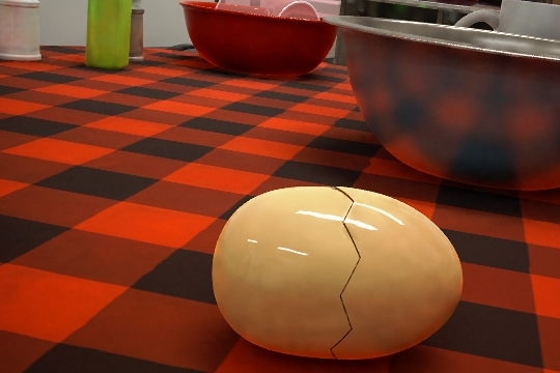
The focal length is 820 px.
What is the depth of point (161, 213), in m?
0.318
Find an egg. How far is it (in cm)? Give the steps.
Position in the image: (420, 268)
Edge pixels: (395, 353), (399, 201)
Size in the image = √((399 - 395)² + (353 - 201)²) = 152 px
Actual size ≈ 3.8 cm
Distance = focal length · actual size / size in the image = 820 · 3.8 / 152 = 20.5 cm
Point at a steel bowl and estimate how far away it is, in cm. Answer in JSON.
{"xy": [429, 99], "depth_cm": 39.1}
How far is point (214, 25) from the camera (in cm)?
74.6
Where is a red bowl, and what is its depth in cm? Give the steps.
Position in the image: (288, 46)
Edge pixels: (187, 31), (328, 51)
Size in the image = √((328 - 187)² + (51 - 31)²) = 142 px
Actual size ≈ 13.5 cm
Distance = focal length · actual size / size in the image = 820 · 13.5 / 142 = 78.0 cm
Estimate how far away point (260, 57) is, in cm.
75.3
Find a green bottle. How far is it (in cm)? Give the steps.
Position in the image: (110, 49)
Edge pixels: (86, 33), (129, 35)
Size in the image = √((129 - 86)² + (35 - 33)²) = 43 px
Actual size ≈ 3.8 cm
Distance = focal length · actual size / size in the image = 820 · 3.8 / 43 = 72.5 cm
